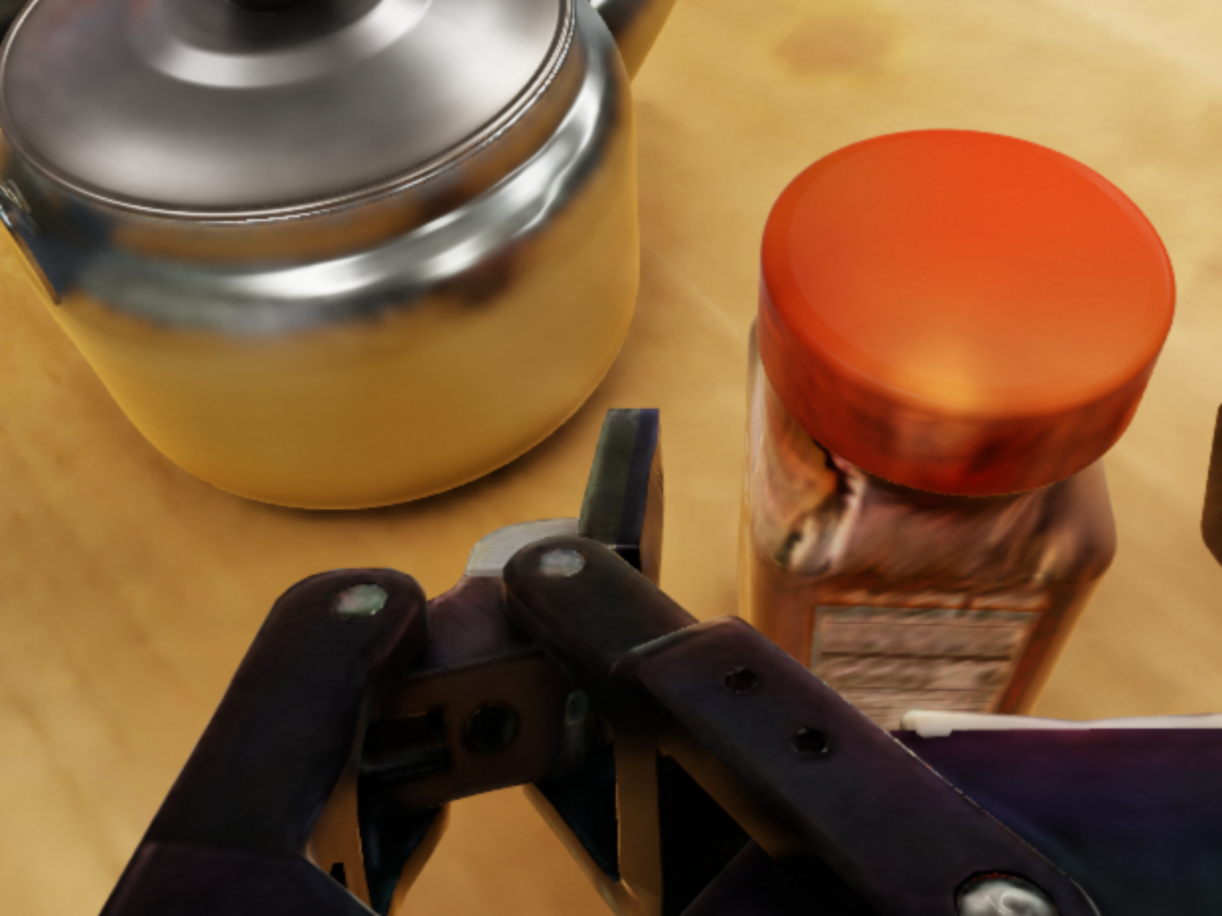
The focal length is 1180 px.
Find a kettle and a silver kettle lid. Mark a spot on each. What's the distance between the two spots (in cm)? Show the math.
Kettle: pixel (210, 326), depth ≈ 18.0 cm
Silver kettle lid: pixel (275, 56), depth ≈ 18.4 cm
Gap in the image plane ≈ 4.3 cm
Depth gap = 18.4 - 18.0 = 0.4 cm
Total distance = √(gap in the image plane² + depth gap²) = √(4.3² + 0.4²) = 4.3 cm
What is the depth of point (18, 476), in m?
0.233
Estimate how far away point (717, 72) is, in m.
0.312
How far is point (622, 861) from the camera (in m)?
0.103
